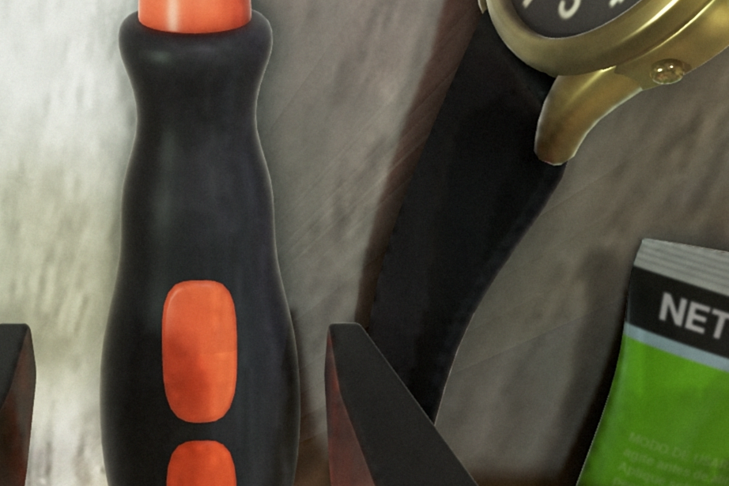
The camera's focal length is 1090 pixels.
Should the TCP slide left or right to align with the spot at [435, 78]?
a: right
b: left
a
Give me the depth of the spot at [224, 339].
a: 0.291 m
b: 0.555 m
c: 0.152 m
d: 1.059 m
c
How far must I translate sideways so my jaws align with the spot at [224, 339]?
0.006 m right
